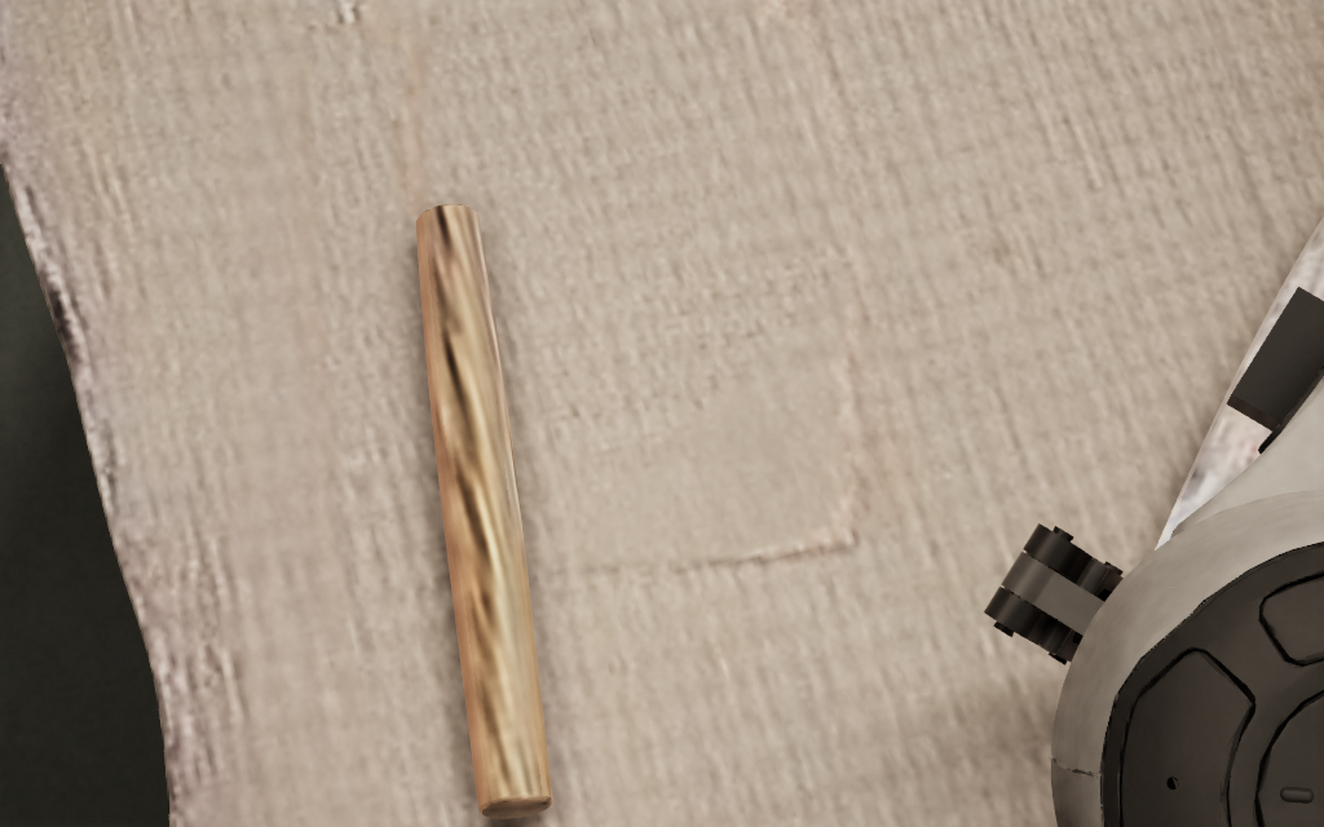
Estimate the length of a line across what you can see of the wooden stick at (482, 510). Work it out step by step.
Actual size ≈ 2.0 cm
Opposite edges: (442, 515), (519, 506)
Size in pixels = √((519 - 442)² + (515 - 506)²) = 78 px
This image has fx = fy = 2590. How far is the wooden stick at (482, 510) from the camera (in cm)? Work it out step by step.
Distance from the camera = focal length · actual size / size in pixels = 2590 · 2.0 / 78 = 66.4 cm
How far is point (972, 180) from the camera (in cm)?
74.6
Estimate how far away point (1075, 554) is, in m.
0.587
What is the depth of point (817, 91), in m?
0.756
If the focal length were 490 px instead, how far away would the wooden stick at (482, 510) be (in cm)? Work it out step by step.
Distance from the camera = focal length · actual size / size in pixels = 490 · 2.0 / 78 = 12.6 cm
